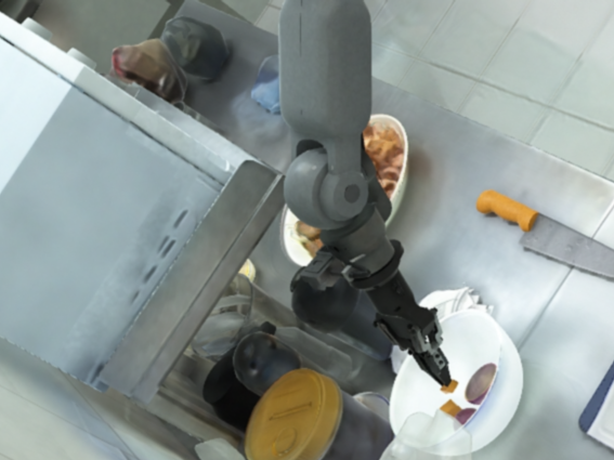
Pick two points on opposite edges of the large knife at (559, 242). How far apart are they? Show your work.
True span ≈ 4.5 cm
Opposite edges: (552, 257), (567, 226)
Span in the image = √((567 - 552)² + (257 - 226)²) = 34 px
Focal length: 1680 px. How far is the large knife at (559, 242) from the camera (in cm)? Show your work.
Distance from the camera = focal length · true span / span in the image = 1680 · 4.5 / 34 = 222.4 cm
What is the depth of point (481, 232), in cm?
227.2
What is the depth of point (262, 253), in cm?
266.6
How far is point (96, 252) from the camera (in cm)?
199.1
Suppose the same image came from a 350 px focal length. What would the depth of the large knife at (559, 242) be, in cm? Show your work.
Distance from the camera = focal length · true span / span in the image = 350 · 4.5 / 34 = 46.3 cm
